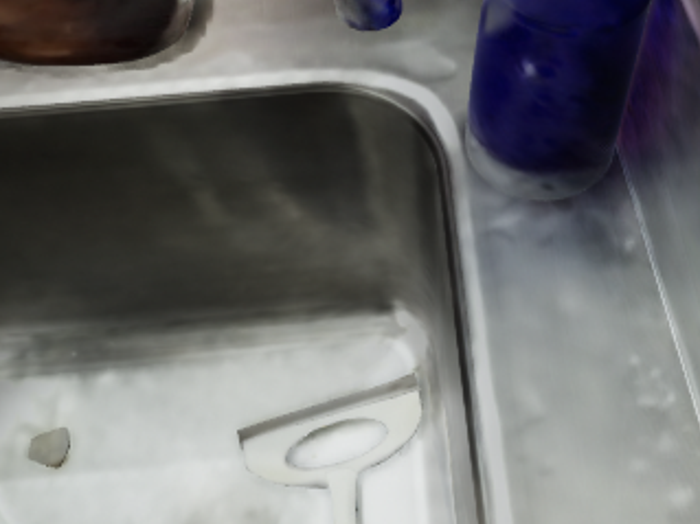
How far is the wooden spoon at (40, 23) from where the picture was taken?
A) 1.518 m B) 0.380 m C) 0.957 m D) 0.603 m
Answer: B) 0.380 m
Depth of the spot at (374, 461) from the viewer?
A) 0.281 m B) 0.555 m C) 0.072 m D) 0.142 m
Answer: B) 0.555 m
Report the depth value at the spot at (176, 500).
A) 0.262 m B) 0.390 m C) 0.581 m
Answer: C) 0.581 m
